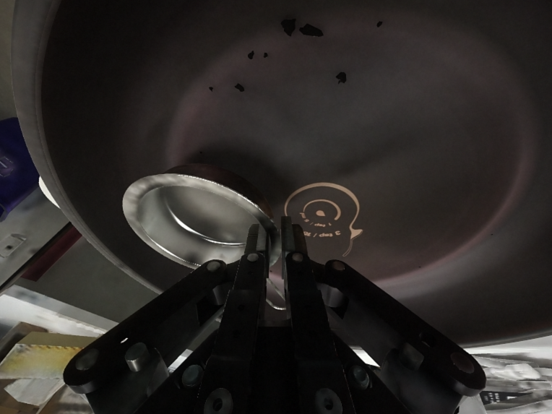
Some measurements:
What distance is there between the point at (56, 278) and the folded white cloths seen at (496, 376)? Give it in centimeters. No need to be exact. Around 178 cm.
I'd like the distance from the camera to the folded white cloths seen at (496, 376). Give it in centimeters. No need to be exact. Around 35 cm.
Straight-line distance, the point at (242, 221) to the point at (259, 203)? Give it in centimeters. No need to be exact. Around 4 cm.
